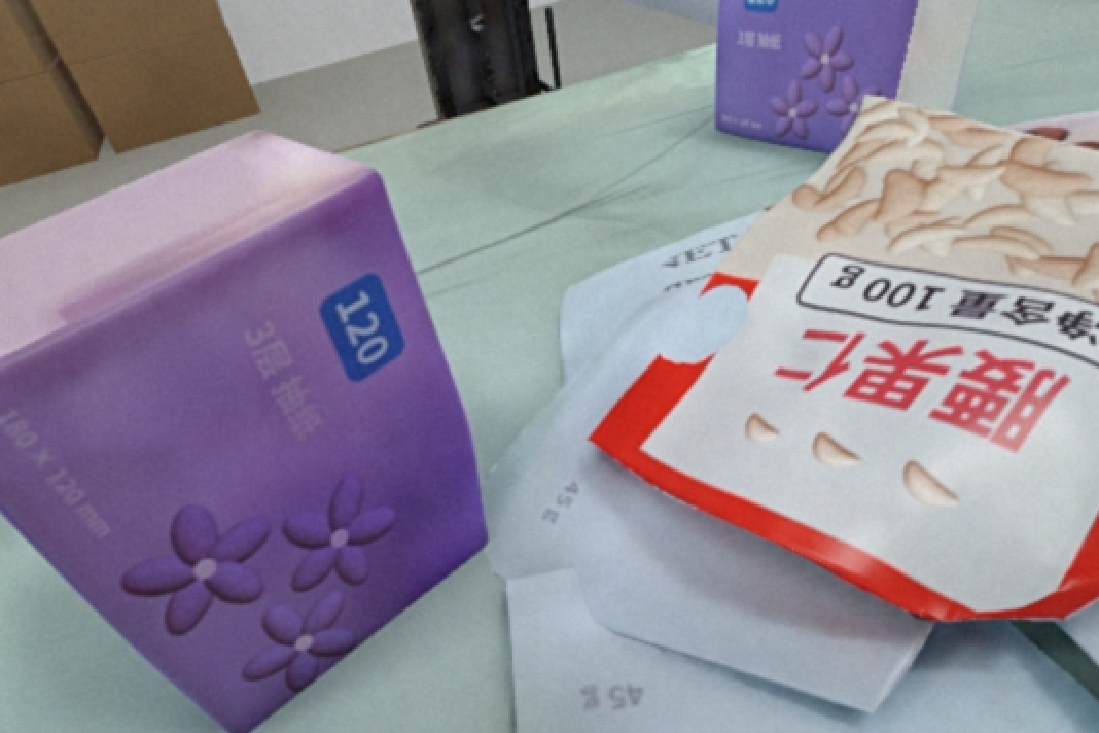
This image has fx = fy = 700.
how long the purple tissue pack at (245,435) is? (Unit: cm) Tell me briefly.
Approximately 14.0 cm.
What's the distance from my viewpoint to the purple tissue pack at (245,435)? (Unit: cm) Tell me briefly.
Around 15.9 cm.
